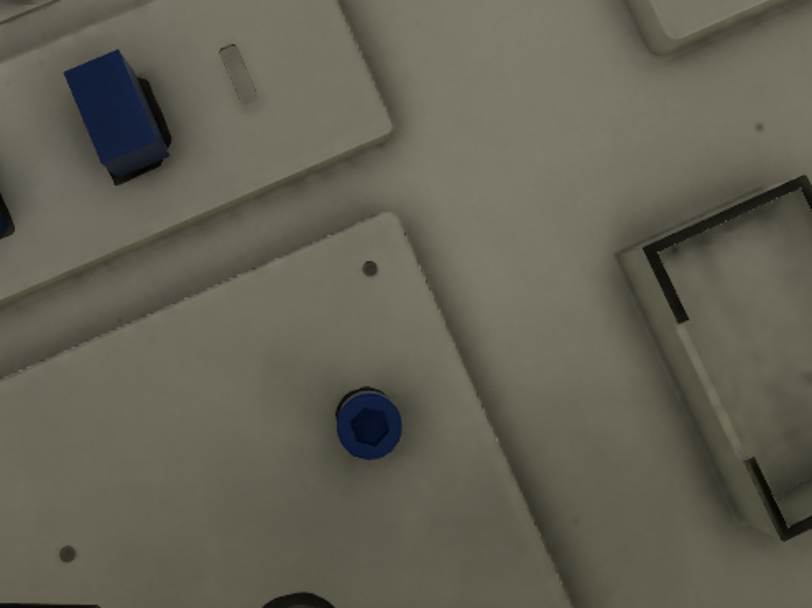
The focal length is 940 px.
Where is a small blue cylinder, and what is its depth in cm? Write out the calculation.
Pixel: (369, 436)
Edge pixels: (369, 391), (369, 460)
Size in pixels = 460 − 391 = 69 px
Real size ≈ 1.3 cm
Distance = focal length × real size ÷ size in pixels = 940 × 1.3 ÷ 69 = 17.7 cm
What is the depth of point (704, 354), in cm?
21.0
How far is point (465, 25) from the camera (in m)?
0.224
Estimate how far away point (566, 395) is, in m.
0.214
